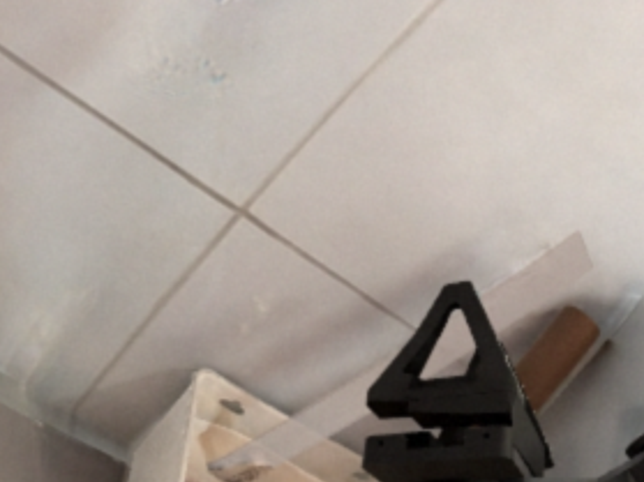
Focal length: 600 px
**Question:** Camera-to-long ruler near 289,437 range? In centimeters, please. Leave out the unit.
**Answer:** 33.5

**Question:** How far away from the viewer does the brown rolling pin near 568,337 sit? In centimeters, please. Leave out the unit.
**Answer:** 34.0

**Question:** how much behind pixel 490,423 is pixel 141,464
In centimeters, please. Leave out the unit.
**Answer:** 10.9

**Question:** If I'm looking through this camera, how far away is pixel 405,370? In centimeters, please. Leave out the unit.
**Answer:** 26.3

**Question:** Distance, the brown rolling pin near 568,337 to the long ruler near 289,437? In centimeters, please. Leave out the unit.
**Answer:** 17.8

